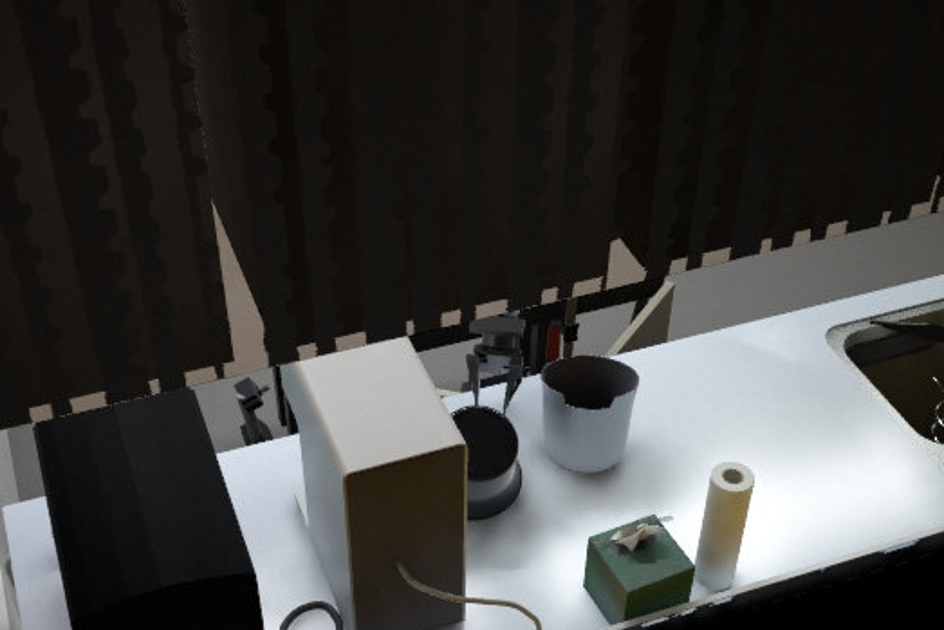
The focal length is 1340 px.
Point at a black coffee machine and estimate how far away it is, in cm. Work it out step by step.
Position in the image: (179, 522)
Edges: (65, 595), (245, 543)
Size in the image = sqrt((245 - 65)**2 + (595 - 543)**2) = 187 px
Real size ~ 23.1 cm
Distance from the camera = focal length * real size / size in the image = 1340 * 23.1 / 187 = 165.5 cm
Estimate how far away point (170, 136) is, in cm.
119.0
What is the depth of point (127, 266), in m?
1.261
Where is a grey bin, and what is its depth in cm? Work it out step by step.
Position in the image: (601, 421)
Edges: (589, 356), (589, 472)
Size in the image = 472 - 356 = 116 px
Real size ~ 20.1 cm
Distance from the camera = focal length * real size / size in the image = 1340 * 20.1 / 116 = 232.2 cm
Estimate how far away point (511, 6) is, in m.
1.227
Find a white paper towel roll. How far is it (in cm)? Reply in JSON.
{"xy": [728, 538], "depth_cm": 199.1}
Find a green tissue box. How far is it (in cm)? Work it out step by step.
Position in the image: (639, 587)
Edges: (621, 525), (651, 613)
Size in the image = sqrt((651 - 621)**2 + (613 - 525)**2) = 93 px
Real size ~ 13.7 cm
Distance from the camera = focal length * real size / size in the image = 1340 * 13.7 / 93 = 197.4 cm
